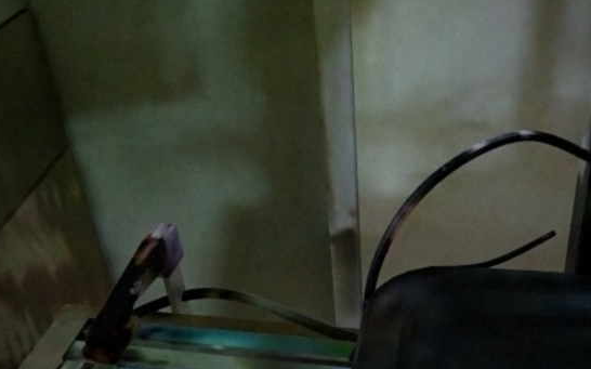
Query: Tell me how much more distant pixel (414, 171) is than pixel (179, 250). (in mm)
Result: 473 mm
Query: What is the distance between the camera and pixel (102, 178)? (in mm)
Result: 1073 mm
Query: What is the distance between pixel (414, 171) and pixel (179, 250), measured point to point? (in mm)
Result: 551 mm
Query: Find the distance between pixel (92, 234) and the camera. (in mm)
Result: 1112 mm
Query: Find the distance between pixel (322, 195) and the camera. (in mm)
Result: 1035 mm
Query: Check whether the distance from the camera to pixel (156, 172) exceeds 500 mm.
Result: yes
Query: Looking at this photo, what's the depth of pixel (297, 172)? (in mm)
Result: 1017 mm
